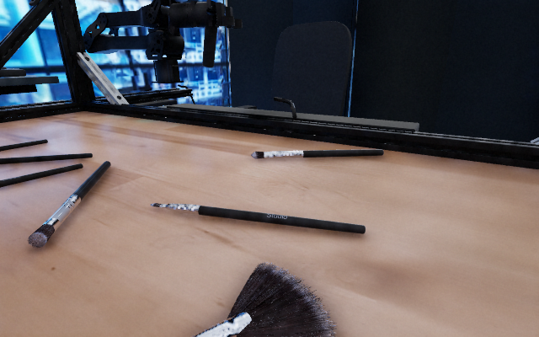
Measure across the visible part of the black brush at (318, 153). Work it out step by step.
Physical size ≈ 13.7 cm
Opposite edges: (251, 155), (384, 152)
Apparent size = √((384 - 251)² + (155 - 152)²) = 133 px
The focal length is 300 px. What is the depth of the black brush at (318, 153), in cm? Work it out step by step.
Distance from the camera = focal length × physical size / apparent size = 300 × 13.7 / 133 = 30.9 cm
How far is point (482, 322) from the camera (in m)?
0.114
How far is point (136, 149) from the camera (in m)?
0.346
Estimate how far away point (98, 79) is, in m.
0.582
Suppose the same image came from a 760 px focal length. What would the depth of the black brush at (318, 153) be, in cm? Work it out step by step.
Distance from the camera = focal length × physical size / apparent size = 760 × 13.7 / 133 = 78.3 cm
